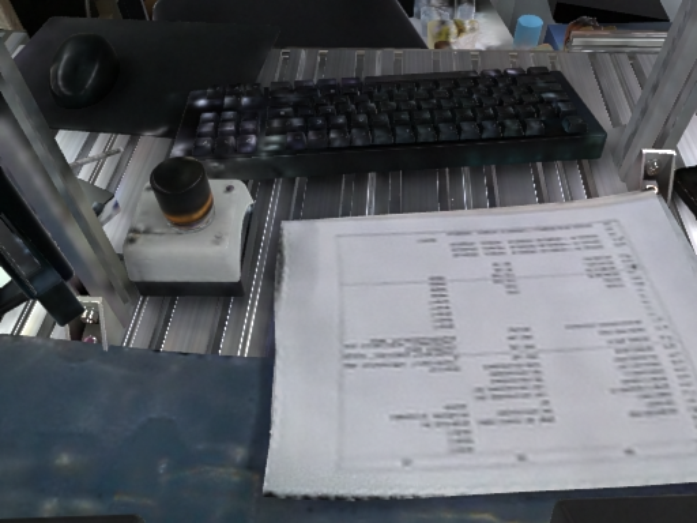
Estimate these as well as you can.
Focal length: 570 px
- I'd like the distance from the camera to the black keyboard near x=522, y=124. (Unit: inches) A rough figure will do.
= 19
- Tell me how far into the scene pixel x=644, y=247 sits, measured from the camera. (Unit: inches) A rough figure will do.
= 16
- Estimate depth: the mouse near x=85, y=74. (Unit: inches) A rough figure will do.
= 21
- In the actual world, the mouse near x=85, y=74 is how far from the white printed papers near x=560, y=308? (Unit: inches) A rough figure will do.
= 18
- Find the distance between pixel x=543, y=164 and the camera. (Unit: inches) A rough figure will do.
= 19
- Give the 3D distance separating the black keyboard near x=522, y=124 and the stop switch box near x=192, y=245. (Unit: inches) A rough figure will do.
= 11
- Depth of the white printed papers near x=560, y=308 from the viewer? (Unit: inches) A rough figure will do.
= 15
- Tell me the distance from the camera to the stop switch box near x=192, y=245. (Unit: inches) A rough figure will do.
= 15
